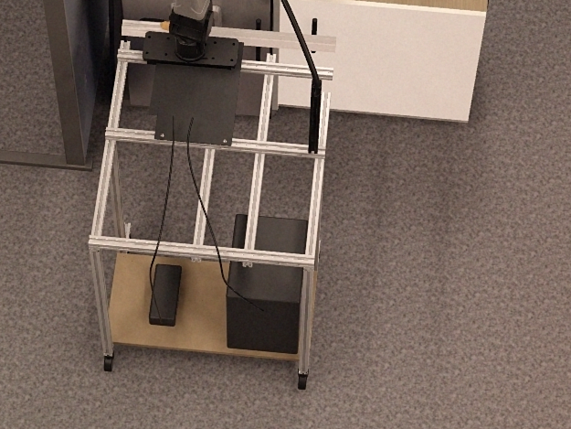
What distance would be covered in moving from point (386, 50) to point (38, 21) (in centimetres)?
93.2

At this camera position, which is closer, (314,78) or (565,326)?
(314,78)

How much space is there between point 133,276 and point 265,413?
43.3cm

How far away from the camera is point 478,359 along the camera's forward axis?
5.028m

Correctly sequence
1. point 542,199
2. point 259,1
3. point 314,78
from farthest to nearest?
point 542,199
point 259,1
point 314,78

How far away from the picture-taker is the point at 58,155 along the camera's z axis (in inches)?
206.49

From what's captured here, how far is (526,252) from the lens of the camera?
5.160 meters

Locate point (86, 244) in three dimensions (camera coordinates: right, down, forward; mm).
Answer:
(-465, 70, 5151)

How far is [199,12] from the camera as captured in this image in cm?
452.2

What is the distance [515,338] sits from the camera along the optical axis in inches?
198.95

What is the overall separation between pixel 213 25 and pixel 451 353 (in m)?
0.923

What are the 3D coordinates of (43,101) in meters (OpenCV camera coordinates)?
(-0.586, -0.274, 5.335)

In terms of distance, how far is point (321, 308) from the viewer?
508.2cm

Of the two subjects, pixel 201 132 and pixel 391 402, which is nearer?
pixel 201 132

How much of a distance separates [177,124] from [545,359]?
1.056 m

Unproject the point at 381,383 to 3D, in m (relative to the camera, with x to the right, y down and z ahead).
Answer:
(0.217, 0.383, 4.995)

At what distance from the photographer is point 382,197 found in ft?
17.138

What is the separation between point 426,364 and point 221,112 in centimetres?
81.8

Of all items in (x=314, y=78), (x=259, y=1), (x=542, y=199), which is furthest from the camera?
(x=542, y=199)

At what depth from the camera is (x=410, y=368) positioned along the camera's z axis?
197.42 inches

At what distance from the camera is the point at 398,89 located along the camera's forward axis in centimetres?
519.5

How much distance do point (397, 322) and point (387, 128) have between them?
0.516 metres

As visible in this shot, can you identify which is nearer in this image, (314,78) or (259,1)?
(314,78)
